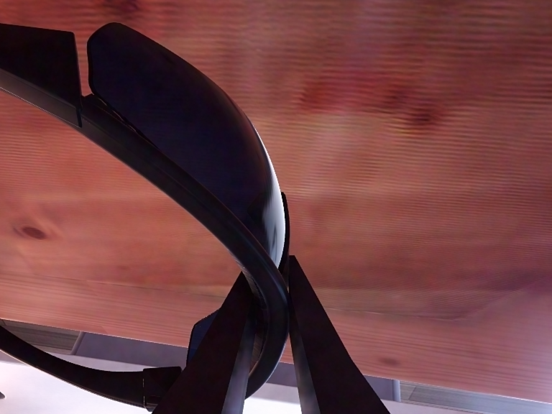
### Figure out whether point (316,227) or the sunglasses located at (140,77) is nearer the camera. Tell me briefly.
The sunglasses located at (140,77), I think.

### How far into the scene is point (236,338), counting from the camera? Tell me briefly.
It's about 110 mm away.

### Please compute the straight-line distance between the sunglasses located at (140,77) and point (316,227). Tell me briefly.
Around 192 mm, point to point.

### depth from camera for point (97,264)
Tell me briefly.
About 333 mm.

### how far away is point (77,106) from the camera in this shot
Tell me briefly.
Depth: 83 mm.

